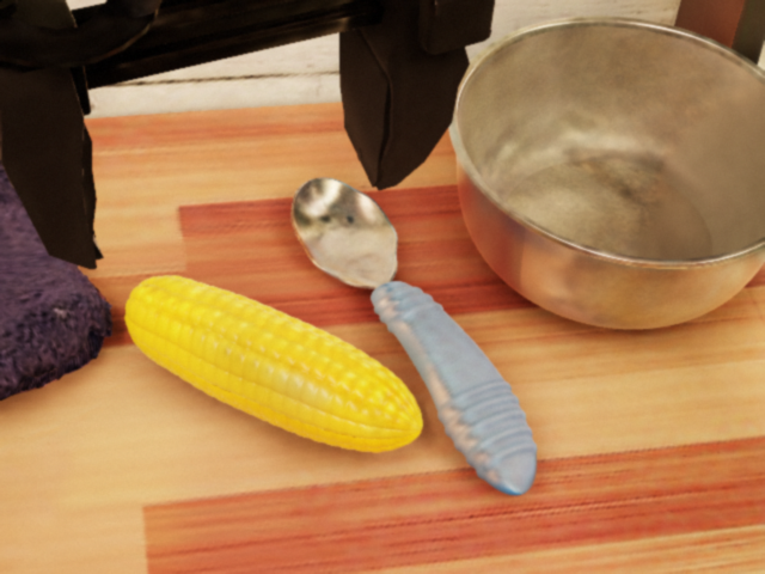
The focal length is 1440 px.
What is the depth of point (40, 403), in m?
0.422
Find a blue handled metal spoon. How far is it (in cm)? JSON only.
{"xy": [464, 384], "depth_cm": 41.7}
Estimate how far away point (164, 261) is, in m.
0.464
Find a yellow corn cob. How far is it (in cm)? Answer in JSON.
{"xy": [298, 368], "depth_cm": 39.8}
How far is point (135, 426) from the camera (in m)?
0.419
